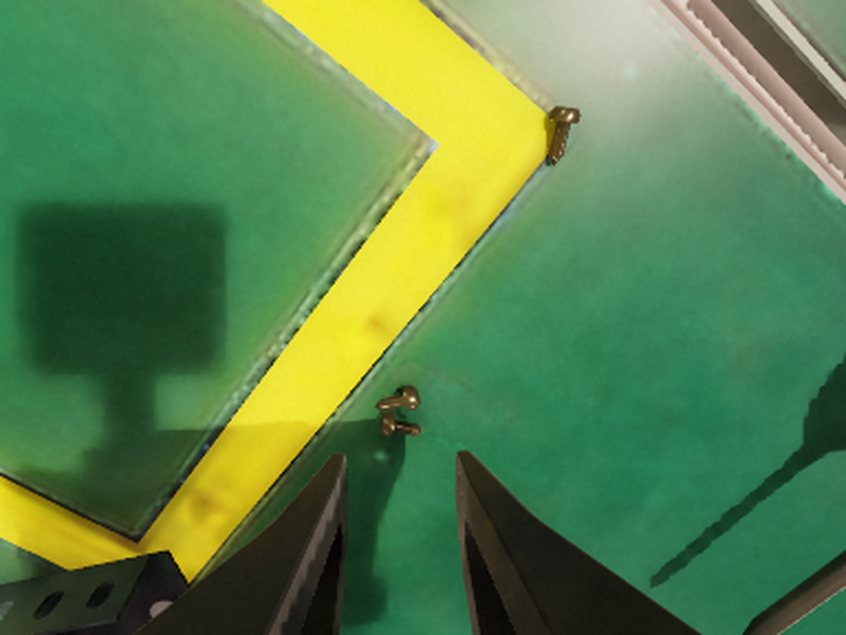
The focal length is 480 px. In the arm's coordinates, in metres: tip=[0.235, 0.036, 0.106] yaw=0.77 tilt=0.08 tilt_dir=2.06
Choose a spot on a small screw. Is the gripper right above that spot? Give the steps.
Small screw: pixel (562, 117)
Going straight down, the gripper lands at: (397, 408)
Offset right in the image ≈ 0.038 m
Offset up in the image ≈ 0.076 m
Image right, in the arm's axes = (cos(yaw), sin(yaw)) = (cos(0.77), sin(0.77)) = (0.718, 0.696)
Image up, in the arm's axes = (-sin(yaw), cos(yaw)) = (-0.696, 0.718)
Move = offset right * image right + offset up * image up = 0.038 * (0.718, 0.696) + 0.076 * (-0.696, 0.718) = (-0.026, 0.081) m
Goal = tip + move = (0.235, 0.036) + (-0.026, 0.081) = (0.209, 0.117) m
Distance to move = sqrt((-0.026)^2 + 0.081^2) = 0.085 m
Lined up (within 0.02 m)? 0.085 >= 0.02, so no
